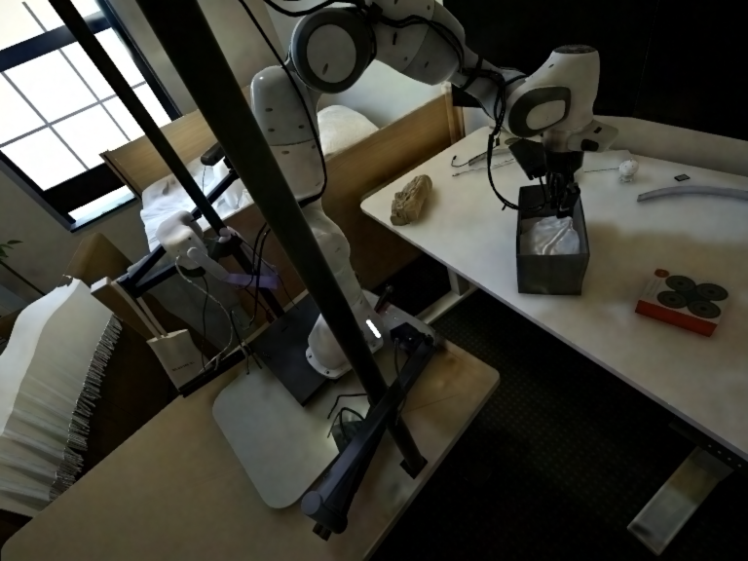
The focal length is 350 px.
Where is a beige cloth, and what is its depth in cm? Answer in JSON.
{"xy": [400, 207], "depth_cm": 118.6}
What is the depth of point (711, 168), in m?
1.001
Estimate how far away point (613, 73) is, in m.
0.919
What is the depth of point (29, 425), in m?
1.146
